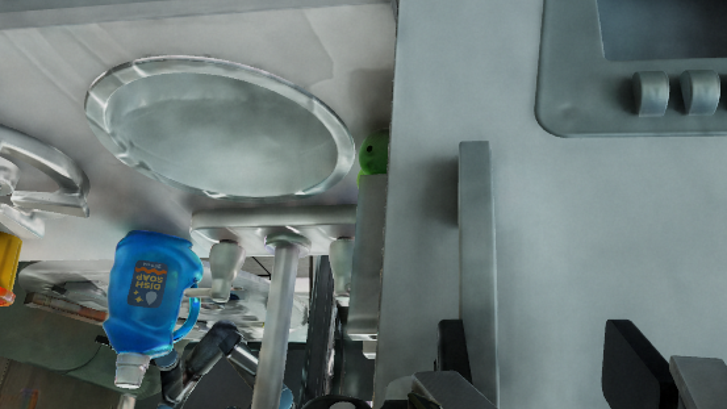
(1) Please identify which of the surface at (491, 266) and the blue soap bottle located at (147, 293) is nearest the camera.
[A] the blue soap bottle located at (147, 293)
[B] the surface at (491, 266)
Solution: [B] the surface at (491, 266)
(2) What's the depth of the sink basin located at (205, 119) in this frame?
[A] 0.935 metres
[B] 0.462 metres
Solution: [B] 0.462 metres
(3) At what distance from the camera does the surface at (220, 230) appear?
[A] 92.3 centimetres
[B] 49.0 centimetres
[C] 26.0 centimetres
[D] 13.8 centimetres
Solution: [B] 49.0 centimetres
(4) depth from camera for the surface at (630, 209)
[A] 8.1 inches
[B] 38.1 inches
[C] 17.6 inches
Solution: [A] 8.1 inches
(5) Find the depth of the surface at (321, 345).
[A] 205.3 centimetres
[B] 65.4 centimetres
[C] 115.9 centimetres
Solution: [A] 205.3 centimetres
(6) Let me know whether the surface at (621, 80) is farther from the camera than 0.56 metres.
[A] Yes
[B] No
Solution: [B] No
